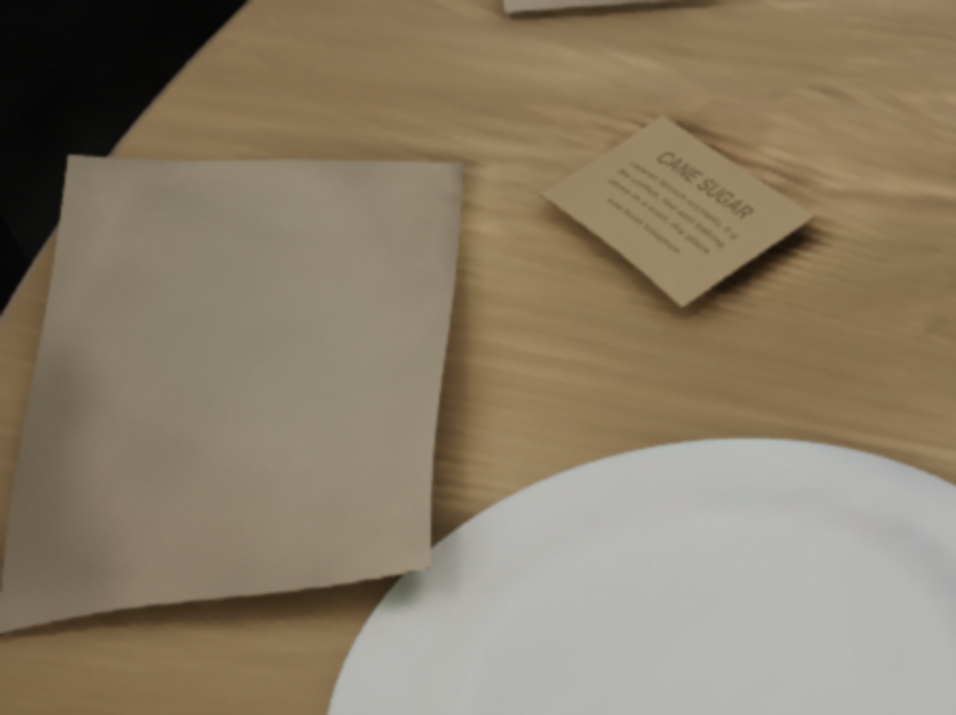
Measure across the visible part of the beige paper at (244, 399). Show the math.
Real size ≈ 10.8 cm
Edge pixels: (33, 381), (436, 417)
Size in the image = √((436 − 33)² + (417 − 381)²) = 405 px
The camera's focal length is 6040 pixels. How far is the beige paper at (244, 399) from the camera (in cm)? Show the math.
Distance from the camera = focal length × real size ÷ size in the image = 6040 × 10.8 ÷ 405 = 161.1 cm
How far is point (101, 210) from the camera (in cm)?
160.2
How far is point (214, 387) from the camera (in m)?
1.55
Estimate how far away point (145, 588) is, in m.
1.50
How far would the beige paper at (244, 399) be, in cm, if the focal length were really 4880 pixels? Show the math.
Distance from the camera = focal length × real size ÷ size in the image = 4880 × 10.8 ÷ 405 = 130.1 cm
